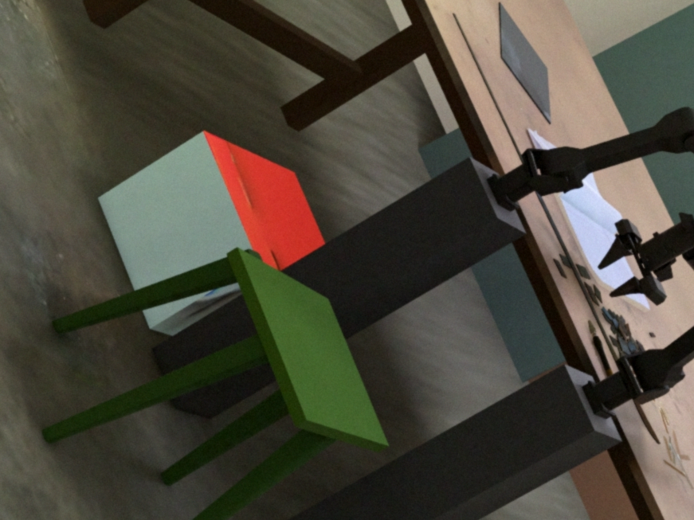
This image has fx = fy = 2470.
| foreground pick, the point at (539, 443) vs the point at (285, 170) | the point at (539, 443) |
| camera-to-point at (213, 75) distance | 20.2 ft |
| closest to lens, the green stool seen at (327, 412) or the point at (248, 67) | the green stool seen at (327, 412) |
| camera depth of the point at (650, 455) | 15.5 ft |
| camera depth of the point at (73, 189) | 16.6 ft |
| the point at (690, 146) depth estimate | 15.4 ft |
